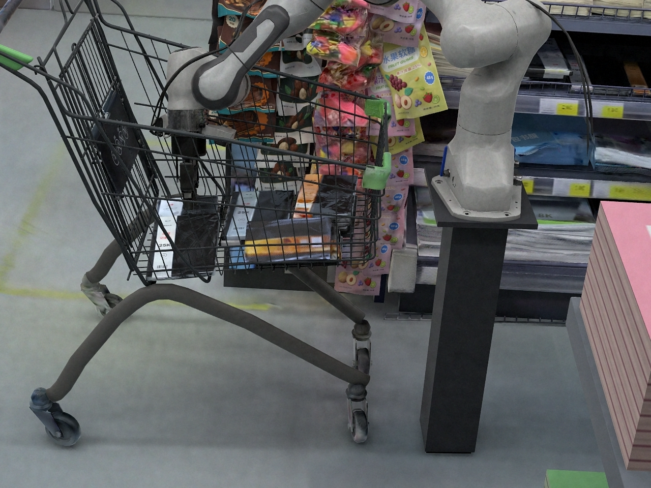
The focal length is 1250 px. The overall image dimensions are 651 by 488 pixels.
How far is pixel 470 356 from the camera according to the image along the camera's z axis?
268.7cm

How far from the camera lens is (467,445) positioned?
9.238 feet

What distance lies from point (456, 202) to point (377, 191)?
20.6 centimetres

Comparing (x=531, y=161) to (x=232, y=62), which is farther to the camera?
(x=531, y=161)

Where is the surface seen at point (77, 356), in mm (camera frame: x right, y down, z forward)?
(-533, 241, 2682)

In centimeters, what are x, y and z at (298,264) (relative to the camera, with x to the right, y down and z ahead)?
(-5.7, 4.2, 260.3)

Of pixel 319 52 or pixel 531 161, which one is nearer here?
pixel 319 52

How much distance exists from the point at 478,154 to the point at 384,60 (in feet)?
1.846

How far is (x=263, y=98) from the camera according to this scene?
9.747 ft

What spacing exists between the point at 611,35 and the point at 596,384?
249.4 centimetres

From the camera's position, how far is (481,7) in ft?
7.730

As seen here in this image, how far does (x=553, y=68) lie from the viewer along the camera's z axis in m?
2.998

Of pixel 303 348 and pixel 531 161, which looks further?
pixel 531 161

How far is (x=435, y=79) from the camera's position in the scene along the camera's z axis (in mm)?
2917

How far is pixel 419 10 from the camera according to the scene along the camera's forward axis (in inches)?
113.01

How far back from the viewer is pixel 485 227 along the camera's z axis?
8.040 ft

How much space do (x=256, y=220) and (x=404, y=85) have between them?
534 mm

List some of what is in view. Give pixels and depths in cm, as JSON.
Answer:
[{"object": "black shopping cart", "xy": [123, 143], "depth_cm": 270.1}]
